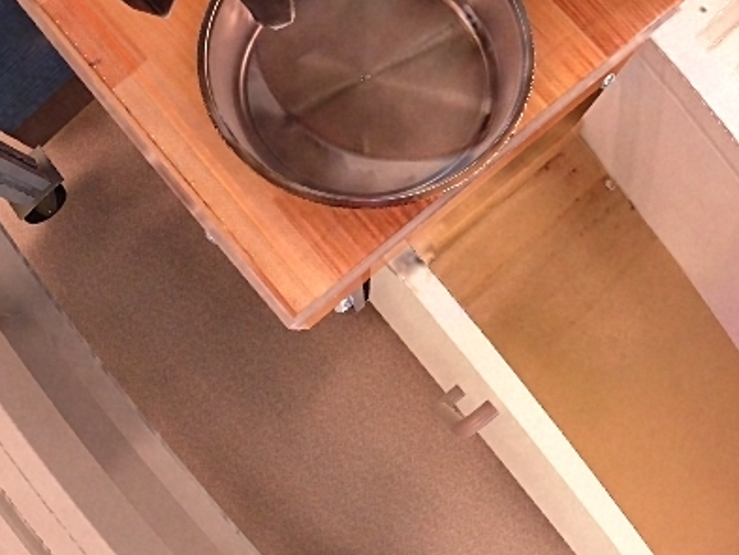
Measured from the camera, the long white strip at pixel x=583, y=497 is 27 centimetres away.
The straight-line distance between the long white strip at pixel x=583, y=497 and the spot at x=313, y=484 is 47 centimetres.
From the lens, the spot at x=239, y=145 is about 18 centimetres away.
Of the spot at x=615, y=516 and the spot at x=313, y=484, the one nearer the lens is the spot at x=615, y=516.
